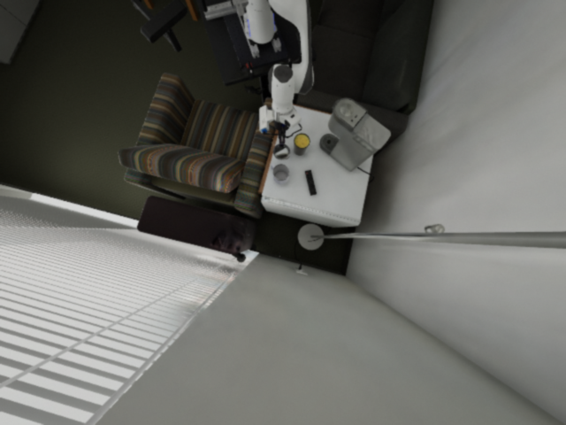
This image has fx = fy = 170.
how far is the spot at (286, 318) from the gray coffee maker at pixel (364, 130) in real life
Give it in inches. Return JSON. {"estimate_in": 31.6}
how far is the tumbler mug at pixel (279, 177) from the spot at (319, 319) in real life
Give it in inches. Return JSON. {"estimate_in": 29.4}
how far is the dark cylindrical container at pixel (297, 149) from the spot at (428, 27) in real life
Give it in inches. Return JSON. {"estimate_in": 53.5}
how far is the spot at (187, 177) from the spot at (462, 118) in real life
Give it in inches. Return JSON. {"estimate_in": 54.0}
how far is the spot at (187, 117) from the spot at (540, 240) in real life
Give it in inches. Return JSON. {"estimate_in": 68.3}
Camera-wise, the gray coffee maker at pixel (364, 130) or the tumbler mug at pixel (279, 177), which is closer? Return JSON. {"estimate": "gray coffee maker"}
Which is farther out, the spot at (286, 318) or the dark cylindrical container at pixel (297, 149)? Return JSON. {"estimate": "dark cylindrical container at pixel (297, 149)"}
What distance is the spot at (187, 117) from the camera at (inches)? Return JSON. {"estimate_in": 53.0}
